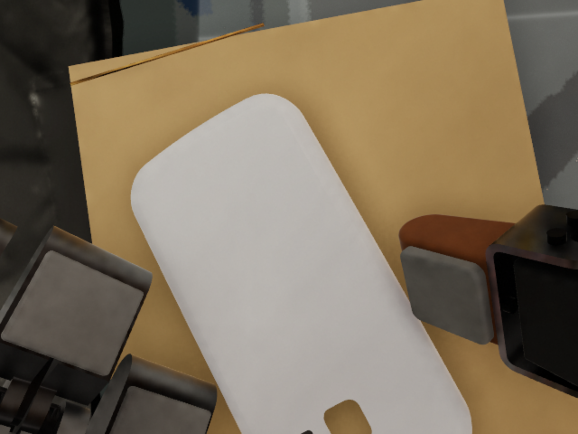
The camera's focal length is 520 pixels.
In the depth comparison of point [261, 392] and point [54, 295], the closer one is point [54, 295].
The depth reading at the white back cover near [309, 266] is 5.9 in.
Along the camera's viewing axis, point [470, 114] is 6.5 in out.
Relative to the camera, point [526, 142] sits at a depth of 6.3 in.
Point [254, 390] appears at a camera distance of 6.1 in.
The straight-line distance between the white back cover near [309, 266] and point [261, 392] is 1.6 in.
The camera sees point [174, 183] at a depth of 6.4 in.
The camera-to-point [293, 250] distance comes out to 6.0 in.
